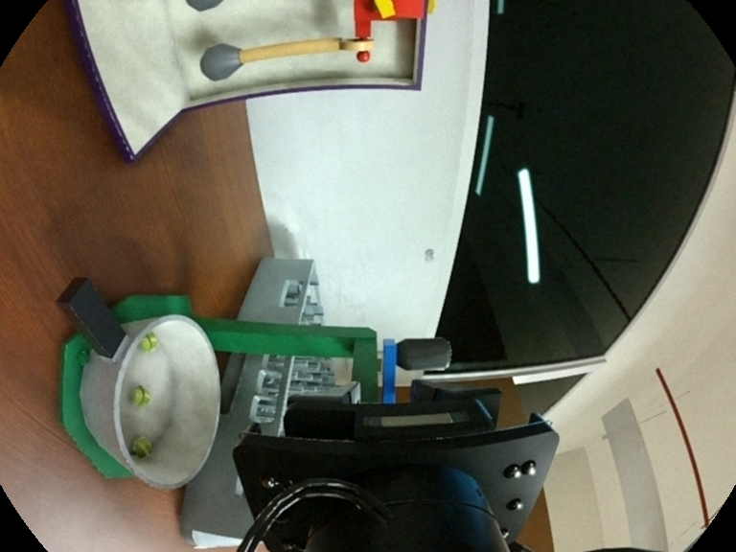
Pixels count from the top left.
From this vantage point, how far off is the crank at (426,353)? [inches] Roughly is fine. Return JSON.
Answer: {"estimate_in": 6}
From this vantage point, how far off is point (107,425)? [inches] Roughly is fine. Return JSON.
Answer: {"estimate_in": 4}
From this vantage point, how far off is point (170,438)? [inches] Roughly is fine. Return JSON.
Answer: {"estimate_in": 8}
